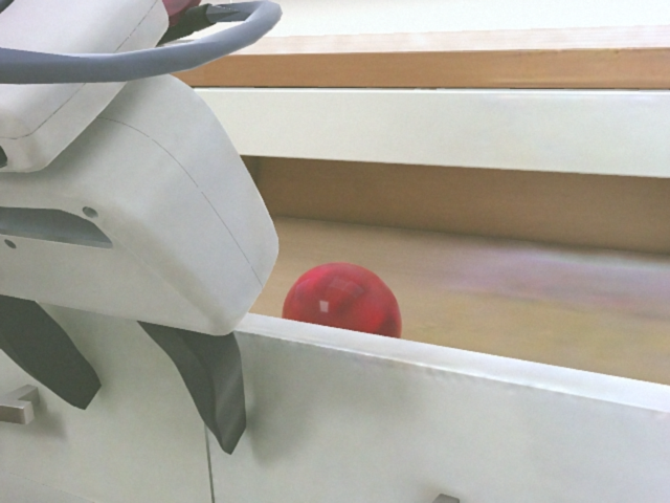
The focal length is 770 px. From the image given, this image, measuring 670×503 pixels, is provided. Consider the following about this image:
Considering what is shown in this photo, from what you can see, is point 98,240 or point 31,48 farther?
point 98,240

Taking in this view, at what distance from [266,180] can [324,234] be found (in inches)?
4.85

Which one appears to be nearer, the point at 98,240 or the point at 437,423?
the point at 98,240

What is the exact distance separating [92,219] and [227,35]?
6.2 centimetres

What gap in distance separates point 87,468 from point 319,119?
1.269 ft

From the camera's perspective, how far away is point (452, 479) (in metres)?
0.30

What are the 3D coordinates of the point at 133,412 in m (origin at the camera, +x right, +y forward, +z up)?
(-0.100, 0.382, -0.079)

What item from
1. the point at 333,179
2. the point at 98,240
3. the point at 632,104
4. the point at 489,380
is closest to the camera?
the point at 98,240

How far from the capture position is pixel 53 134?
0.604 ft

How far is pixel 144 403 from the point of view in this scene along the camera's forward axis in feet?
1.24

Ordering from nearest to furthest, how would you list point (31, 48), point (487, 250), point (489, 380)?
1. point (31, 48)
2. point (489, 380)
3. point (487, 250)

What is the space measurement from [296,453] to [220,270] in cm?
14.0

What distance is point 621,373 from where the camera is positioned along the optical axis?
19.90 inches

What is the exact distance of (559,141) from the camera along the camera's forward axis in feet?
1.97

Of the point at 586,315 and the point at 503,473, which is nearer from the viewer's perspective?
the point at 503,473

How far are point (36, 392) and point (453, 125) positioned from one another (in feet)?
1.27

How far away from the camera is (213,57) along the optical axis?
168mm

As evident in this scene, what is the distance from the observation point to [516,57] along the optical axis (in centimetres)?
60.4

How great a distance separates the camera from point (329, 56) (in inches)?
26.78

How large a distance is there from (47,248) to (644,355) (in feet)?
1.38

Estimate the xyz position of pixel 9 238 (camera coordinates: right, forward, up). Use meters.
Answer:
(-0.105, 0.249, 0.004)

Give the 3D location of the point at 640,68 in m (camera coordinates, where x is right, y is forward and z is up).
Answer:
(0.222, 0.564, 0.133)

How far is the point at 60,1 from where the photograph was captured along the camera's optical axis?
0.646ft
